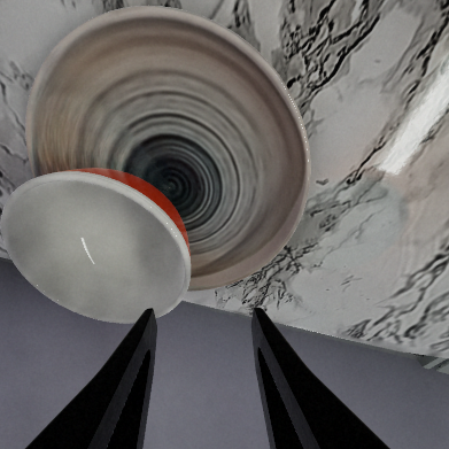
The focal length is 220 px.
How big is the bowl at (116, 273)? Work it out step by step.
True size ≈ 11.6 cm
Edges: (4, 245), (189, 245)
Size in the image = 189 - 4 = 185 px
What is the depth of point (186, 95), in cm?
13.3
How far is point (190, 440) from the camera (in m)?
0.200
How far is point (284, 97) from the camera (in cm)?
11.3
